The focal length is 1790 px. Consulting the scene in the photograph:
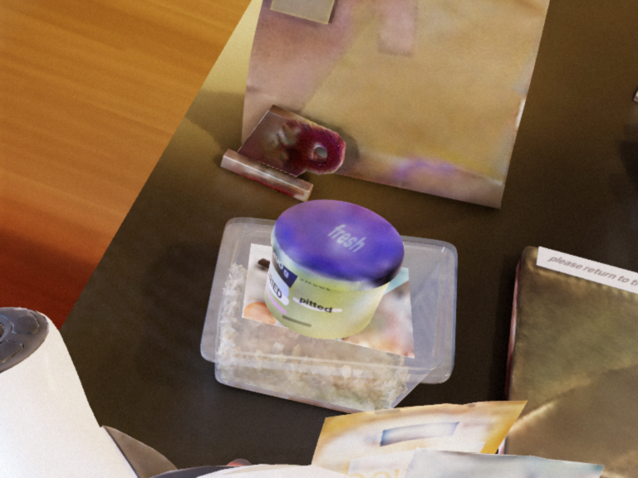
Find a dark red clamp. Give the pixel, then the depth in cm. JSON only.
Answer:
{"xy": [257, 159], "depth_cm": 150.9}

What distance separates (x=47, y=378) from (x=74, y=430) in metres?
0.03

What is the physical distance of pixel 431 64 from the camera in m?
1.43

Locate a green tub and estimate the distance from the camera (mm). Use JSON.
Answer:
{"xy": [358, 235], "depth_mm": 1284}

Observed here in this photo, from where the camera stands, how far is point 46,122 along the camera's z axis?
2.75m

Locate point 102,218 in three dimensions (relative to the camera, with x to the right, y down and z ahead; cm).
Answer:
(-31.5, -3.0, 261.3)

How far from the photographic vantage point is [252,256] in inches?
52.47

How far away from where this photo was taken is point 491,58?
4.624 ft

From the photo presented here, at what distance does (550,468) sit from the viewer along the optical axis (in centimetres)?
104.2

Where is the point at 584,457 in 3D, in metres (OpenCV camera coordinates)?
(0.195, 0.161, 1.317)

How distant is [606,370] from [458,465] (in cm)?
40.2

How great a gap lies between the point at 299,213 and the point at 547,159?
431 mm

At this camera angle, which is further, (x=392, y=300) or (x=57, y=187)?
(x=57, y=187)

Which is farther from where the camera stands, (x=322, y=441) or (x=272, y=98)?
(x=272, y=98)

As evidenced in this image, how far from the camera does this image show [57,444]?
734mm

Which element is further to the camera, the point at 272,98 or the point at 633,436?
the point at 272,98

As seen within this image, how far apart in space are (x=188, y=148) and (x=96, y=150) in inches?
48.64

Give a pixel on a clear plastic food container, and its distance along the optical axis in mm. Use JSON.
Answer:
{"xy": [410, 311], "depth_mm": 1332}

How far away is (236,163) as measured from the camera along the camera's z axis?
150.2 centimetres

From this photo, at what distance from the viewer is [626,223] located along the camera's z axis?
1604 millimetres
